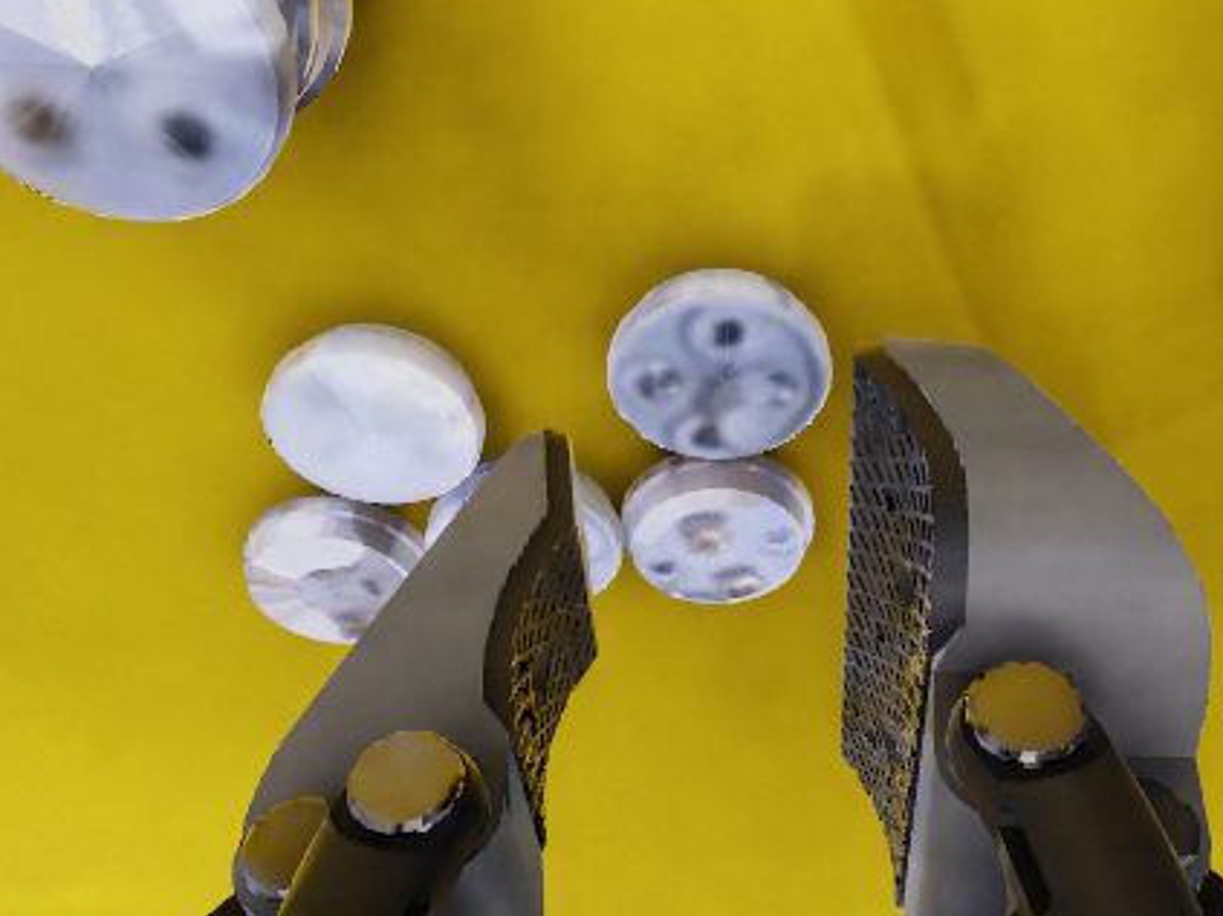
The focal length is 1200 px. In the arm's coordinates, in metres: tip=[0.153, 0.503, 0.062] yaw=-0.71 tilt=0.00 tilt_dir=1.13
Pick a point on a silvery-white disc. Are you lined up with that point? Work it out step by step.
Silvery-white disc: pixel (738, 339)
Spot straight below the gripper: (712, 388)
Gap right in the image ≈ 0.003 m
Gap up in the image ≈ 0.007 m
Image right, in the arm's axes = (cos(yaw), sin(yaw)) = (cos(-0.71), sin(-0.71)) = (0.758, -0.652)
Image up, in the arm's axes = (-sin(yaw), cos(yaw)) = (0.652, 0.758)
Move = gap right × image right + gap up × image up = 0.003 × (0.758, -0.652) + 0.007 × (0.652, 0.758) = (0.007, 0.003) m
New position = tip + move = (0.153, 0.503) + (0.007, 0.003) = (0.160, 0.506) m
Length of the move = √(0.007² + 0.003²) = 0.008 m
Lined up (within 0.02 m)? 0.008 < 0.02, so yes
